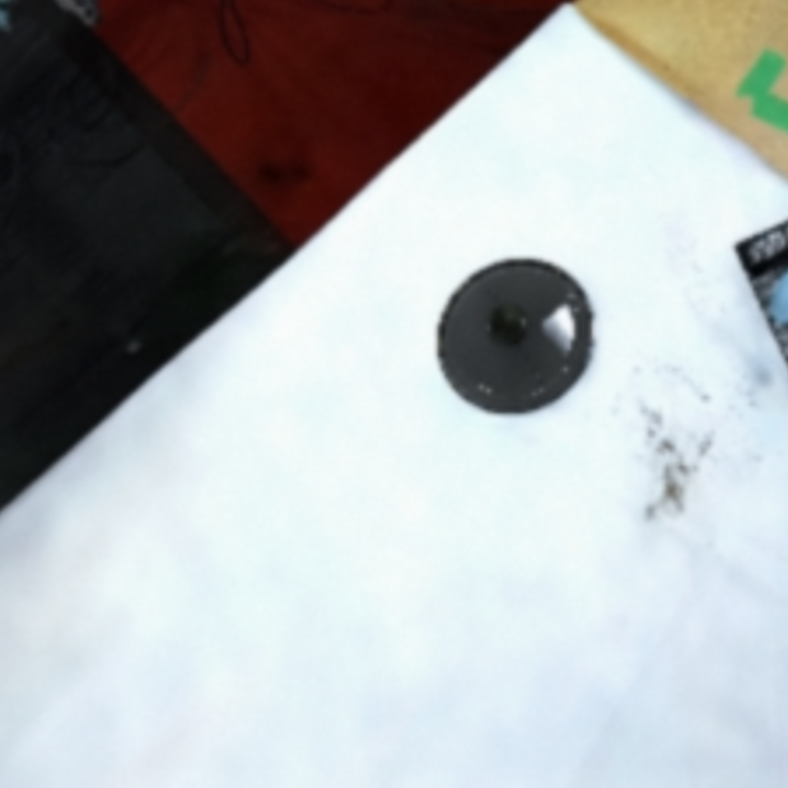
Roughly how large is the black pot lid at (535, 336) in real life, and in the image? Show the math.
Physical span ~ 12.0 cm
Edge pixels: (438, 336), (594, 336)
Span in pixels = 594 - 438 = 156 px
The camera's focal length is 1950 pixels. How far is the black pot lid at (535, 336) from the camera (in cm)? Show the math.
Depth = focal length * physical span / span in pixels = 1950 * 12.0 / 156 = 150.0 cm
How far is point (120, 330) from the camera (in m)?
2.379
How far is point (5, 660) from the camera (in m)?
1.483
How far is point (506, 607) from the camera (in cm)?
141.8
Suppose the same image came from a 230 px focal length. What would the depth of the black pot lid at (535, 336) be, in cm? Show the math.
Depth = focal length * physical span / span in pixels = 230 * 12.0 / 156 = 17.7 cm
